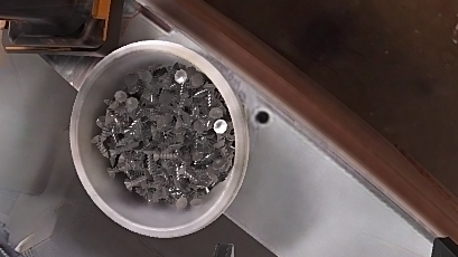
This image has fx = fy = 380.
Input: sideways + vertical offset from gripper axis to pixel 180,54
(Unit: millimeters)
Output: Left 75 mm, then up 90 mm.
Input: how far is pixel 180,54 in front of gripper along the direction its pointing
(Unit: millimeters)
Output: Approximately 46 mm.
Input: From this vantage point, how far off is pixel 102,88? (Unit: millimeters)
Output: Approximately 221 mm.
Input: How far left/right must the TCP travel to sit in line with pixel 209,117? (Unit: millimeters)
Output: Left 61 mm.
